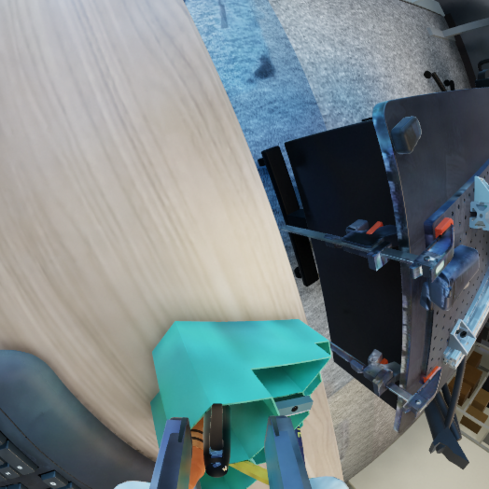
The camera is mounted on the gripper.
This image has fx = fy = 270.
Q: fingertips to point [467, 272], full move in tool frame pls
1: right 296 millimeters, then up 2 millimeters, then forward 154 millimeters
2: left 296 millimeters, then up 2 millimeters, then forward 154 millimeters
A: 1
Q: Tell me the along-axis distance from the gripper's tips to point [163, 253].
1: 206 millimeters
2: 426 millimeters
3: 100 millimeters
4: 49 millimeters
A: 3
Q: fingertips to point [157, 13], forward component along the gripper's axis only?
1: 99 millimeters
2: 203 millimeters
3: 142 millimeters
A: 1
Q: What horizontal-and-vertical displacement aligns the gripper with point [157, 13]?
1: left 48 millimeters, then up 213 millimeters
2: left 48 millimeters, then down 213 millimeters
3: right 48 millimeters, then down 213 millimeters
4: right 48 millimeters, then up 213 millimeters
A: 1
Q: wrist view, how much up or down to line the jaws with point [163, 253]?
1: up 43 millimeters
2: down 43 millimeters
A: 1
Q: For the next grasp on point [163, 253], shift left or shift right?
1: left
2: right
A: 1
